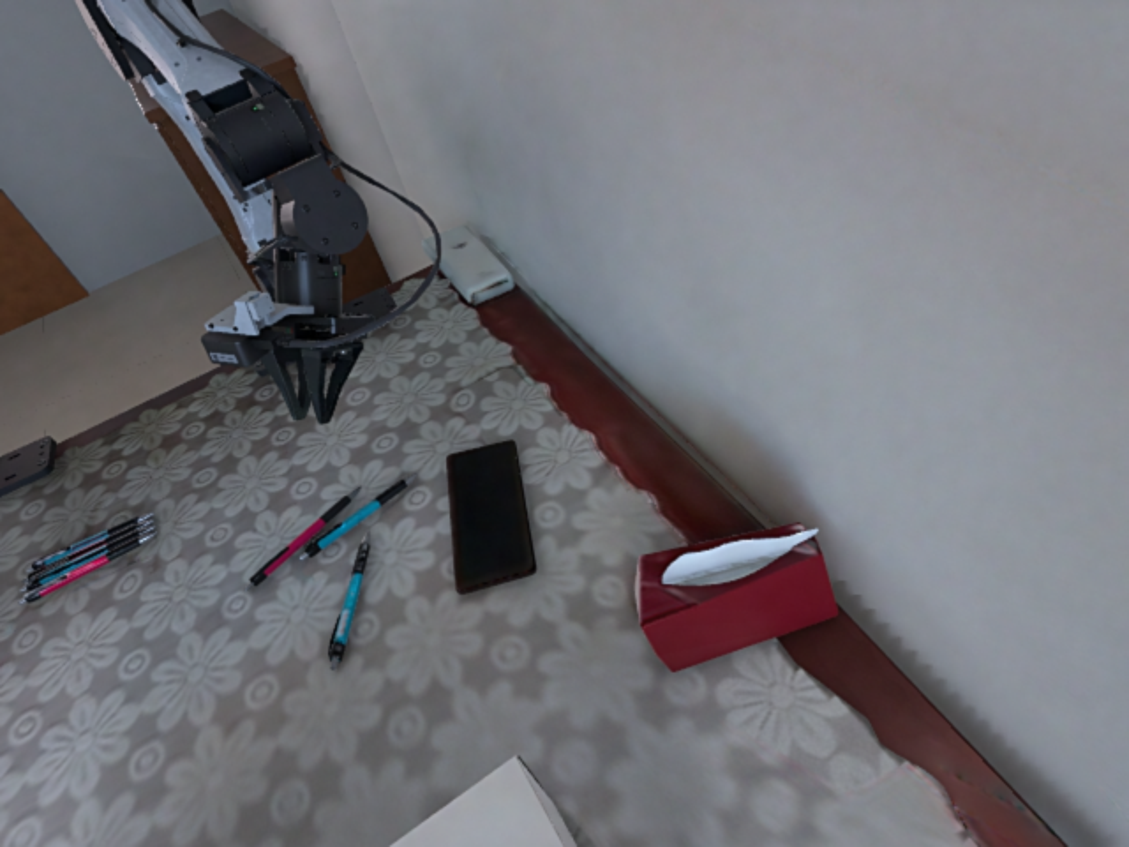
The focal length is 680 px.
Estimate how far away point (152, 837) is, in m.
0.507
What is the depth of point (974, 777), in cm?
43.1
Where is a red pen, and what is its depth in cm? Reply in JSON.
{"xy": [272, 563], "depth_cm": 65.3}
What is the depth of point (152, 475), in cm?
80.0
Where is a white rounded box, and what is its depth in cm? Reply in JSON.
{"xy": [468, 270], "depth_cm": 93.0}
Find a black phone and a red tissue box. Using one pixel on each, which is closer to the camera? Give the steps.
Black phone: at (491, 537), depth ≈ 62.7 cm
Red tissue box: at (678, 637), depth ≈ 48.6 cm
Depths: 48.6 < 62.7
Closer to the camera: red tissue box
